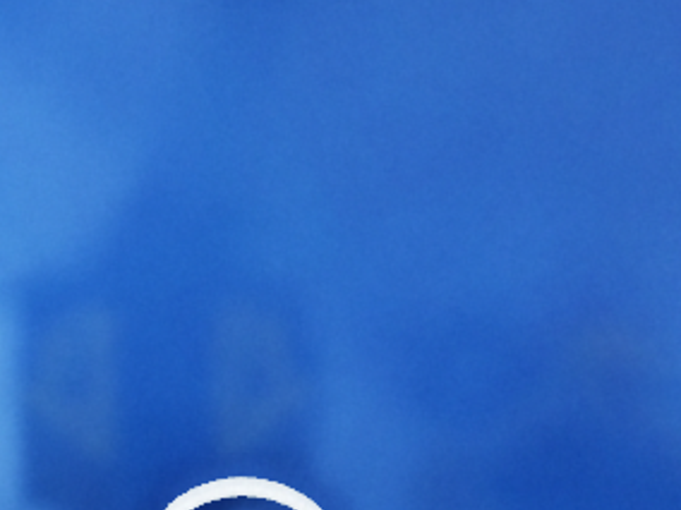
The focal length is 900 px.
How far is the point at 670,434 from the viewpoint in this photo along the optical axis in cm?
20.8

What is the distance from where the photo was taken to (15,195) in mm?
171

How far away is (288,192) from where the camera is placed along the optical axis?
0.594 feet

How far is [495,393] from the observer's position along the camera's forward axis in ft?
0.652

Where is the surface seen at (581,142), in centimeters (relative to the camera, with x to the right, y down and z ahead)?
(4.7, -2.3, 19.0)

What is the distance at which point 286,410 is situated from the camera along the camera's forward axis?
0.191 m

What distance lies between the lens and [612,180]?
0.632 ft

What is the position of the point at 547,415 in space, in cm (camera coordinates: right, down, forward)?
(4.2, 3.3, 20.2)

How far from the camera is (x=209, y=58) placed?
17.2 cm

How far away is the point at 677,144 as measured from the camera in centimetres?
19.3

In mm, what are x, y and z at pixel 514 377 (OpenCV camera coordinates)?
(35, 25, 199)

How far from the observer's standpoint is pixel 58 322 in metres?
0.178
